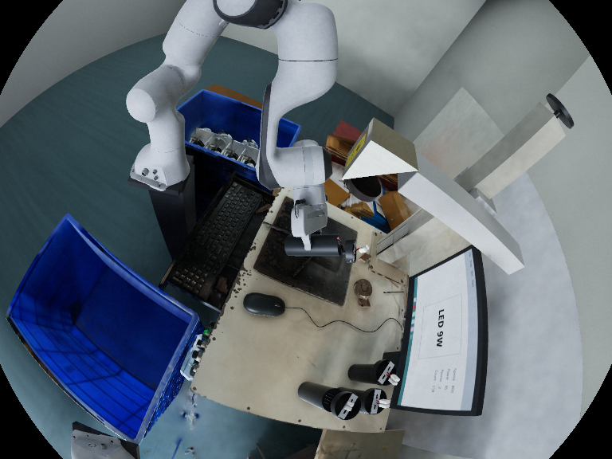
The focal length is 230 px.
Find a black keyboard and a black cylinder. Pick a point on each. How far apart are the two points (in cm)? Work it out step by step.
Black keyboard: at (219, 241), depth ~ 73.0 cm
Black cylinder: at (330, 243), depth ~ 61.1 cm
Gap in the image plane ~ 35.3 cm
Depth gap = 73.0 - 61.1 = 11.9 cm
Distance = sqrt(gap in the image plane**2 + depth gap**2) = sqrt(35.3**2 + 11.9**2) = 37.3 cm
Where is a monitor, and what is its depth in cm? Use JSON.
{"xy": [453, 284], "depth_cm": 52.7}
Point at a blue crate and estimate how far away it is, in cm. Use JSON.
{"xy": [137, 341], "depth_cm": 74.0}
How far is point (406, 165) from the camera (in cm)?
38.8
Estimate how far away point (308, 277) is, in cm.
72.1
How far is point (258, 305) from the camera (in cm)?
59.3
